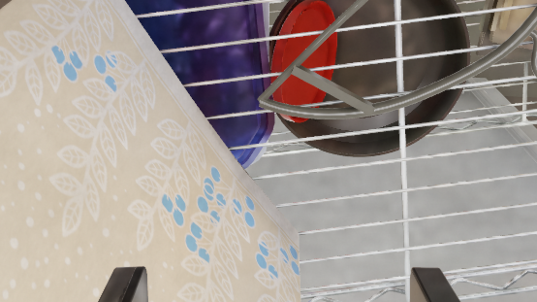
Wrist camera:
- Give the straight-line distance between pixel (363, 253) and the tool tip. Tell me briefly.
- Close to 429 mm.
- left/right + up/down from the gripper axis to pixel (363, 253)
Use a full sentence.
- The gripper should go 89 mm to the right and 152 mm down.
